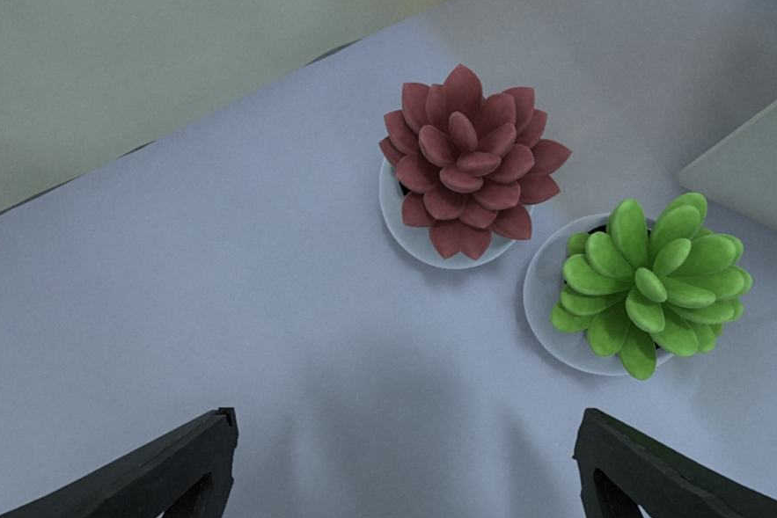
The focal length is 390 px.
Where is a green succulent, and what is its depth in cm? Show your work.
Location: (621, 299)
Edges: (604, 213), (669, 358)
Size in pixels = sqrt((669 - 604)**2 + (358 - 213)**2) = 159 px
Actual size ~ 5.6 cm
Depth = focal length * actual size / size in pixels = 390 * 5.6 / 159 = 13.7 cm
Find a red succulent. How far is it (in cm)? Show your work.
Location: (436, 178)
Edges: (433, 265), (492, 94)
Size in pixels = sqrt((492 - 433)**2 + (265 - 94)**2) = 181 px
Actual size ~ 6.3 cm
Depth = focal length * actual size / size in pixels = 390 * 6.3 / 181 = 13.6 cm
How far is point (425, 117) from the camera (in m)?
0.128
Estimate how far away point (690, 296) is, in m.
0.109
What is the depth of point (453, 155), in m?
0.128
